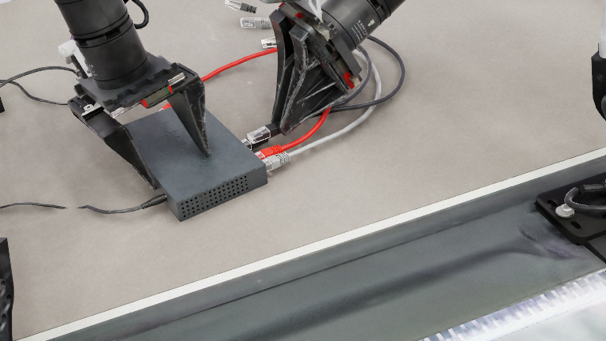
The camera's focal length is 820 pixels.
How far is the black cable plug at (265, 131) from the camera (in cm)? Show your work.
Physical size ≈ 3.4 cm
Endpoints: (247, 138), (278, 127)
Size in pixels = √((278 − 247)² + (138 − 127)²) = 33 px
Depth = focal length × physical size / size in pixels = 820 × 3.4 / 33 = 84.5 cm
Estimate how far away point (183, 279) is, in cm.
73.6
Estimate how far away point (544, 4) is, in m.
1.107
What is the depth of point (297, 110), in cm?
85.7
